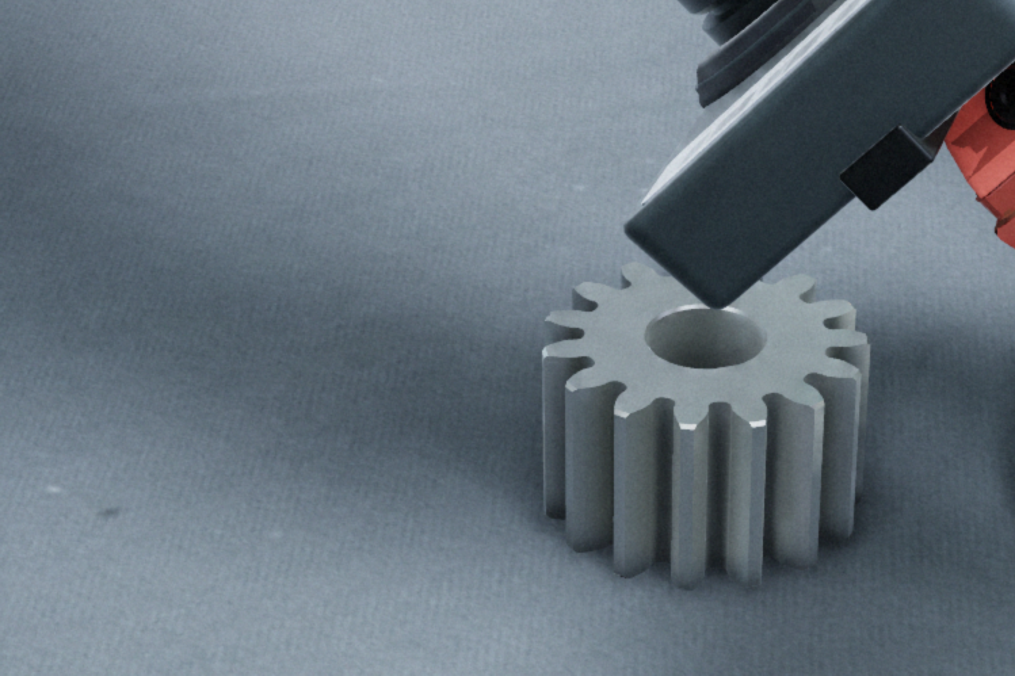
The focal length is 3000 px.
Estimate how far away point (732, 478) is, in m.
0.38
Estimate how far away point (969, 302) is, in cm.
44.4
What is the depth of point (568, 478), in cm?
38.3
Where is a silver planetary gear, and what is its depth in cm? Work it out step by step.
Position in the image: (667, 462)
Edges: (543, 419), (865, 437)
Size in the image = sqrt((865 - 543)^2 + (437 - 419)^2) = 323 px
Real size ≈ 4.1 cm
Distance = focal length * real size / size in the image = 3000 * 4.1 / 323 = 38.1 cm
